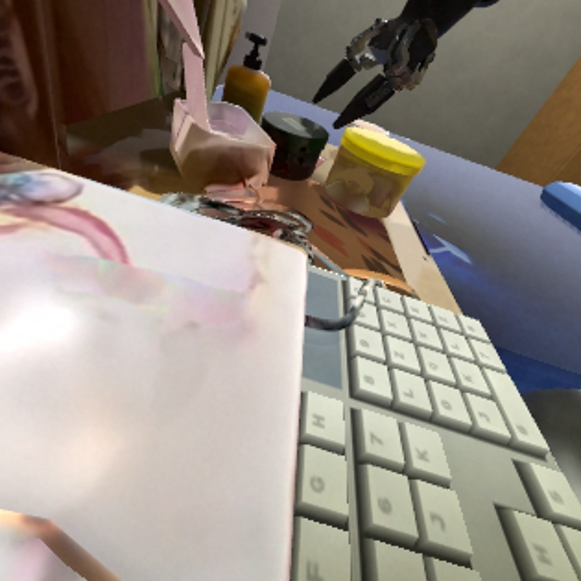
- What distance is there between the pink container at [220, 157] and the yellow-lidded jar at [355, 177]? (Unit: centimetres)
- 14.5 centimetres
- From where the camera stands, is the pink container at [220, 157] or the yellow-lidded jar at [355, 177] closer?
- The pink container
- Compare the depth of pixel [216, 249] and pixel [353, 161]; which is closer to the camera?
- Pixel [216, 249]
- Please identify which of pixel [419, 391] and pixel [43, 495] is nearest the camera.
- Pixel [43, 495]
